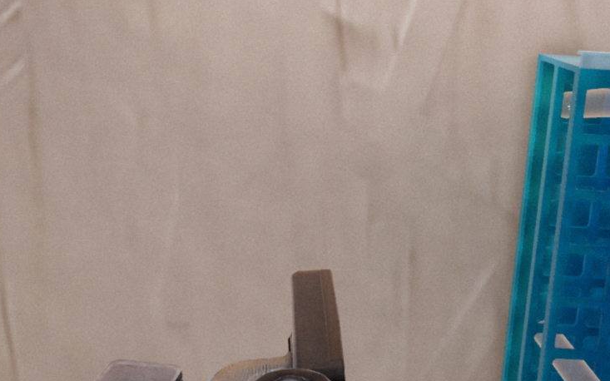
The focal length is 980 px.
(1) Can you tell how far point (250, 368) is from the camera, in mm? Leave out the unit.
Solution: 137
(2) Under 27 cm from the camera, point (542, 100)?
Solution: No.
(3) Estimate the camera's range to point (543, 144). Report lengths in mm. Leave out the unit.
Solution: 450
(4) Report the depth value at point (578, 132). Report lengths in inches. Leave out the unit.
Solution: 15.3
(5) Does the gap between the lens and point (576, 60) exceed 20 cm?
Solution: Yes.
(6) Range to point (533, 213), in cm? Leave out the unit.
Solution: 45.7
